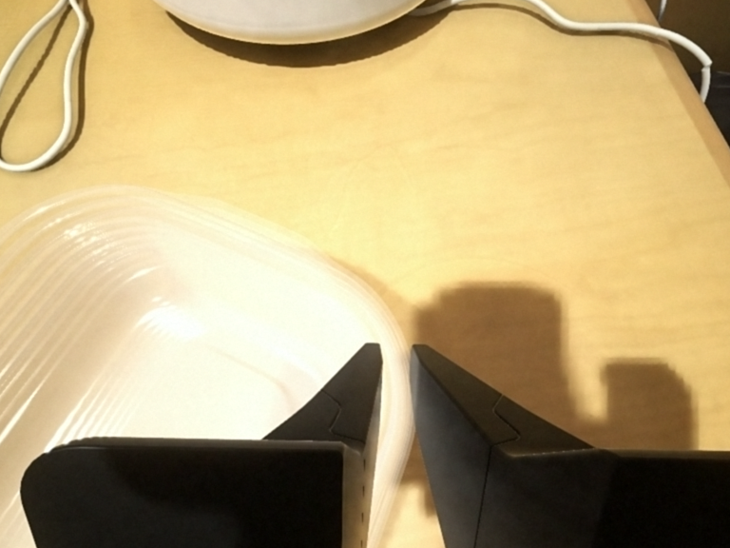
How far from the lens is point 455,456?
69 millimetres

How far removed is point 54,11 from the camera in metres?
0.302

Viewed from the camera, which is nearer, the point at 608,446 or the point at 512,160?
the point at 608,446

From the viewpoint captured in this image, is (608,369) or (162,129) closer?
(608,369)

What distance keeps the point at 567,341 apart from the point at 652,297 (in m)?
0.057

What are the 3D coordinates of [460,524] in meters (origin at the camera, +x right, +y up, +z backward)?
(0.017, -0.044, -0.067)

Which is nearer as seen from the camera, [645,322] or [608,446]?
[608,446]

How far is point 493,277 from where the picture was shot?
0.223 meters

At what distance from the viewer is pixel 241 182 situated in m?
0.250

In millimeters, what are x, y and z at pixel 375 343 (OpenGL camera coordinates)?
(3, -19, -103)

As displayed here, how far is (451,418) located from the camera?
0.234 feet

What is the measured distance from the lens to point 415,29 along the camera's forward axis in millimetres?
302

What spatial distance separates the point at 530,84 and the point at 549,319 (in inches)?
6.75

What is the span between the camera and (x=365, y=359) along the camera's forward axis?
0.298 ft

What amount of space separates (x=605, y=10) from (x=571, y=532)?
0.387 meters

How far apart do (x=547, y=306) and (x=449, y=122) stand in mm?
138

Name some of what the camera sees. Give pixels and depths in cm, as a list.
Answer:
- rice cooker power cord (61, 6): 30.7 cm

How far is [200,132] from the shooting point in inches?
10.46
